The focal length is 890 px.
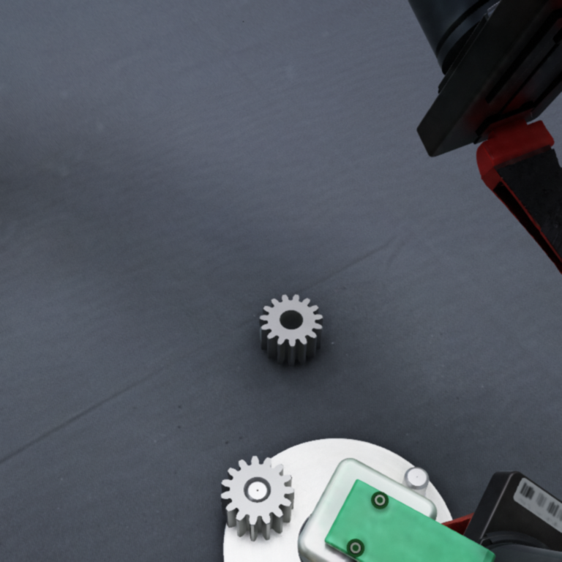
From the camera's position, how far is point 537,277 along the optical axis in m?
0.646

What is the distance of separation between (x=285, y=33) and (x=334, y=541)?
579mm

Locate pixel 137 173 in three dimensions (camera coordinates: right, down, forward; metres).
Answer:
(-0.113, -0.085, 0.702)

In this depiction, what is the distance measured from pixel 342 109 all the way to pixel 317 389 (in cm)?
27.1

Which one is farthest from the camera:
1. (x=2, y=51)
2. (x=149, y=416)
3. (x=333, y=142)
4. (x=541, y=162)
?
(x=2, y=51)

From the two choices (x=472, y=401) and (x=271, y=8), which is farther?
(x=271, y=8)

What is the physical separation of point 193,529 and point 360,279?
0.711ft

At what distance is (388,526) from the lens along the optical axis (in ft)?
1.068

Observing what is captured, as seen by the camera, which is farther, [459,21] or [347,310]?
[347,310]

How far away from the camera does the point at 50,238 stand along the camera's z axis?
66.1 centimetres

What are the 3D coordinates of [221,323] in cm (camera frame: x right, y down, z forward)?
(-4.1, 3.0, 61.8)

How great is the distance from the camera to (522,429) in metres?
0.572

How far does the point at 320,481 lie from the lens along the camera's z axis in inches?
21.29

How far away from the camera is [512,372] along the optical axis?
59.8 cm

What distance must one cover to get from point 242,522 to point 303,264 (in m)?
0.212

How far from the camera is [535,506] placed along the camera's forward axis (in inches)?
14.24

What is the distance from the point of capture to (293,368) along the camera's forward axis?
59.7 centimetres

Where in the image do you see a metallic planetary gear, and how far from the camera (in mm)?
(239, 517), 499 mm
